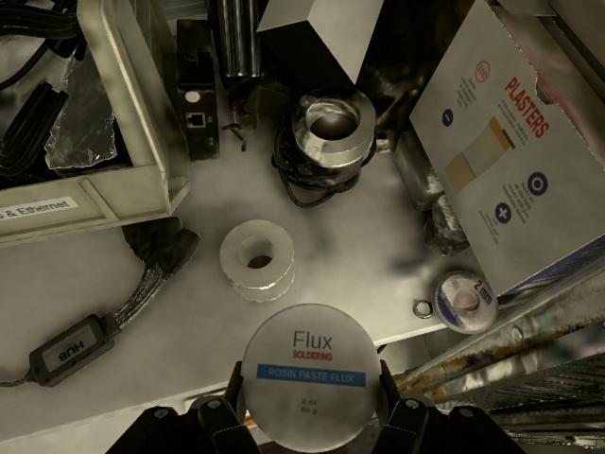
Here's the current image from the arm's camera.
What's the distance to the spot at pixel (254, 414) from the camera position? Reply in plain English.
Answer:
6.6 inches or so.
depth of the usb hub at pixel (152, 240)
Reply in plain English.
Answer:
12.1 inches from the camera.
In this photo, does the coiled black cables at pixel (46, 26) lie less than 4 inches from the point the shot was taken from? Return a boolean.
Answer:
false
distance from the usb hub at pixel (152, 240) to the coiled black cables at pixel (46, 26)? Reply in plain English.
Answer:
Looks like 6.2 inches.
Which is more close to camera, the spot at pixel (307, 392) or the spot at pixel (106, 183)? Reply in plain English.
Answer:
Should be the spot at pixel (307, 392).
I'd like the distance from the camera to the spot at pixel (531, 114). Reply in plain English.
Answer:
The depth is 8.1 inches.
